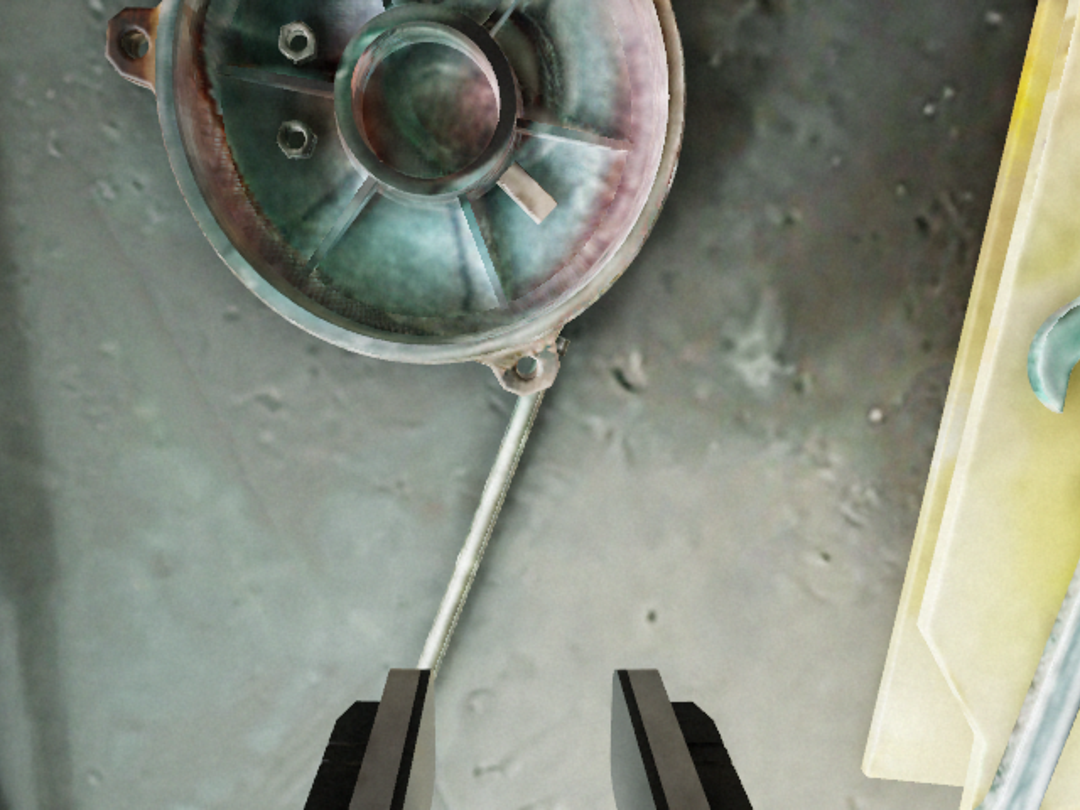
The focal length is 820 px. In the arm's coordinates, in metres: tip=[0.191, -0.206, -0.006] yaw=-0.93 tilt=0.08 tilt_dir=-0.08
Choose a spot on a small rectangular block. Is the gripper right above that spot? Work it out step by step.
Small rectangular block: at (517, 181)
Spot straight below the gripper: (499, 550)
Error right in the picture ≈ 0.004 m
Error up in the picture ≈ 0.093 m
Picture right, in the arm's axes = (cos(yaw), sin(yaw)) = (cos(-0.93), sin(-0.93)) = (0.598, -0.802)
Picture up, in the arm's axes = (-sin(yaw), cos(yaw)) = (0.802, 0.598)
Move = error right · picture right + error up · picture up = 0.004 · (0.598, -0.802) + 0.093 · (0.802, 0.598) = (0.077, 0.052) m
Target = tip + move = (0.191, -0.206) + (0.077, 0.052) = (0.268, -0.154) m
Length of the move = √(0.077² + 0.052²) = 0.093 m
Lined up (within 0.02 m)? 0.093 ≥ 0.02, so no
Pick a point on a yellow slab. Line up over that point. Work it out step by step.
Yellow slab: at (976, 626)
Spot straight below the gripper: (499, 550)
Error right in the picture ≈ 0.099 m
Error up in the picture ≈ -0.001 m
Picture right, in the arm's axes = (cos(yaw), sin(yaw)) = (cos(-0.93), sin(-0.93)) = (0.598, -0.802)
Picture up, in the arm's axes = (-sin(yaw), cos(yaw)) = (0.802, 0.598)
Move = error right · picture right + error up · picture up = 0.099 · (0.598, -0.802) + (-0.001) · (0.802, 0.598) = (0.058, -0.080) m
Target = tip + move = (0.191, -0.206) + (0.058, -0.080) = (0.249, -0.286) m
Length of the move = √(0.058² + (-0.080)²) = 0.099 m
Already lined up (within 0.02 m)? 0.099 ≥ 0.02, so no
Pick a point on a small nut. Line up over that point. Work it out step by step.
Small nut: at (306, 54)
Spot straight below the gripper: (499, 550)
Error right in the picture ≈ -0.043 m
Error up in the picture ≈ 0.121 m
Picture right, in the arm's axes = (cos(yaw), sin(yaw)) = (cos(-0.93), sin(-0.93)) = (0.598, -0.802)
Picture up, in the arm's axes = (-sin(yaw), cos(yaw)) = (0.802, 0.598)
Move = error right · picture right + error up · picture up = -0.043 · (0.598, -0.802) + 0.121 · (0.802, 0.598) = (0.071, 0.107) m
Target = tip + move = (0.191, -0.206) + (0.071, 0.107) = (0.262, -0.099) m
Length of the move = √(0.071² + 0.107²) = 0.128 m
Already lined up (within 0.02 m)? 0.128 ≥ 0.02, so no
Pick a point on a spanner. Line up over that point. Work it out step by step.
Spanner: at (1013, 783)
Spot straight below the gripper: (499, 550)
Error right in the picture ≈ 0.106 m
Error up in the picture ≈ -0.035 m
Picture right, in the arm's axes = (cos(yaw), sin(yaw)) = (cos(-0.93), sin(-0.93)) = (0.598, -0.802)
Picture up, in the arm's axes = (-sin(yaw), cos(yaw)) = (0.802, 0.598)
Move = error right · picture right + error up · picture up = 0.106 · (0.598, -0.802) + (-0.035) · (0.802, 0.598) = (0.035, -0.106) m
Target = tip + move = (0.191, -0.206) + (0.035, -0.106) = (0.226, -0.312) m
Length of the move = √(0.035² + (-0.106)²) = 0.112 m
Already lined up (within 0.02 m)? 0.112 ≥ 0.02, so no
